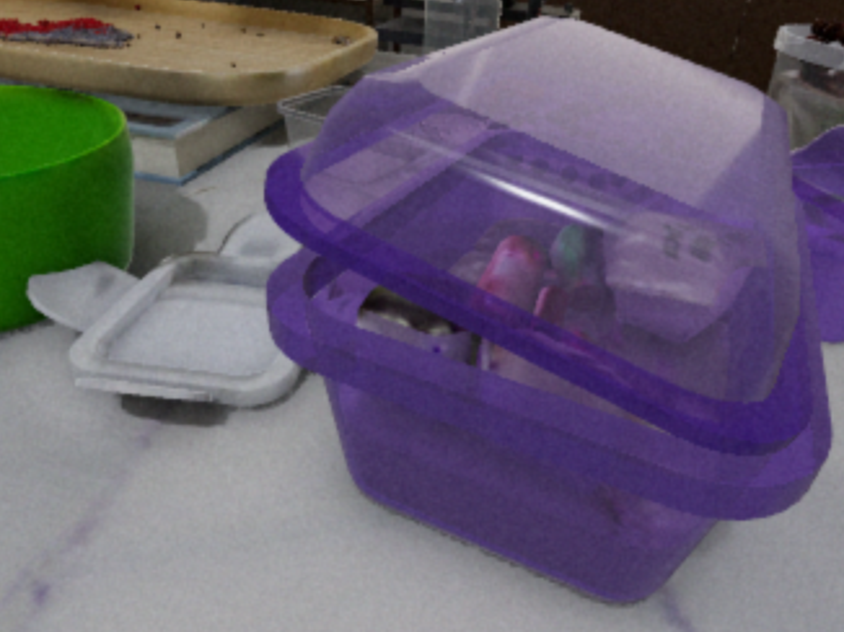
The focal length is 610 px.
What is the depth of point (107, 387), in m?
0.13
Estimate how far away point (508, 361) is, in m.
0.10
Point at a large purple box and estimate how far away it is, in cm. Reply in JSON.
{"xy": [630, 205], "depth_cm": 8.5}
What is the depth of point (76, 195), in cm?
17.4
